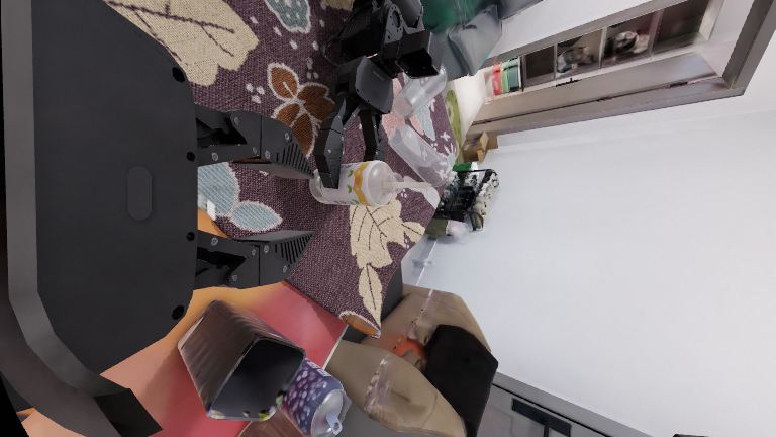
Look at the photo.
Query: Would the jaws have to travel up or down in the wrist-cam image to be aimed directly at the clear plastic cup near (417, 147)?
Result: up
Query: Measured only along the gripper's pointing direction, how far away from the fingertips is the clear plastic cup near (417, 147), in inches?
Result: about 13 inches
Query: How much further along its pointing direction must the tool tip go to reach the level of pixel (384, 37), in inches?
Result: about 5 inches
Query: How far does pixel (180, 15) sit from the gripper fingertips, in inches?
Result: about 10 inches
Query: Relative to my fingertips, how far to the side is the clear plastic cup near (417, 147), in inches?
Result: 5 inches right
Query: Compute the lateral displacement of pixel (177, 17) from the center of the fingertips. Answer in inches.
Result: 6 inches left
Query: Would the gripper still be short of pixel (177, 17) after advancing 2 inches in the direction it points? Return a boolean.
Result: false
